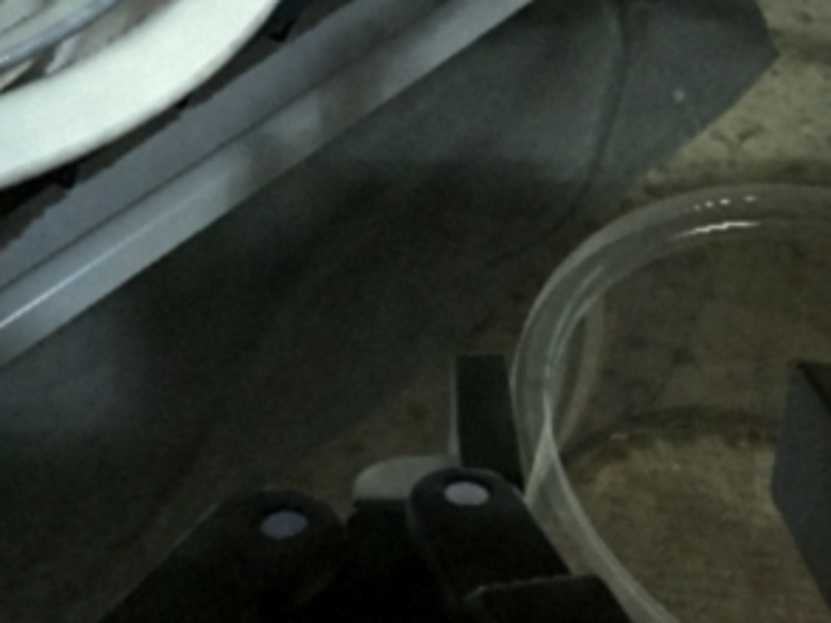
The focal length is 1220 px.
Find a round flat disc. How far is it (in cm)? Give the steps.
Pixel: (722, 514)
Opposite edges: (671, 496), (751, 544)
Size in the image = √((751 − 671)² + (544 − 496)²) = 93 px
Real size ≈ 2.3 cm
Depth = focal length × real size ÷ size in the image = 1220 × 2.3 ÷ 93 = 30.2 cm
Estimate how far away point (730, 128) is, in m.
0.409
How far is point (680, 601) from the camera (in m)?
0.286
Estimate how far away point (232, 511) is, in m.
0.121
